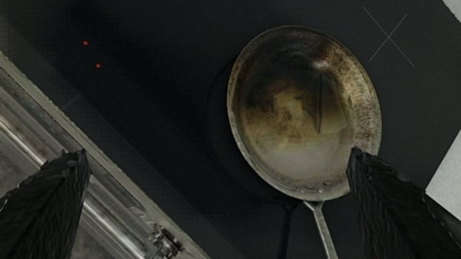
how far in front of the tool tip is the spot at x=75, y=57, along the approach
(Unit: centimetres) About 31.0cm
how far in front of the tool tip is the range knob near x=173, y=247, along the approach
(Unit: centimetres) About 20.8cm
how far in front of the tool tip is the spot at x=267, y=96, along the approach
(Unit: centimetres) About 34.6cm
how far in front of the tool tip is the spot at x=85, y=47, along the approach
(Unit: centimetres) About 32.1cm
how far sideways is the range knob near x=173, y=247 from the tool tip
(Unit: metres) Left 0.062m
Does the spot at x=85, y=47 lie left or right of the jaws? Left
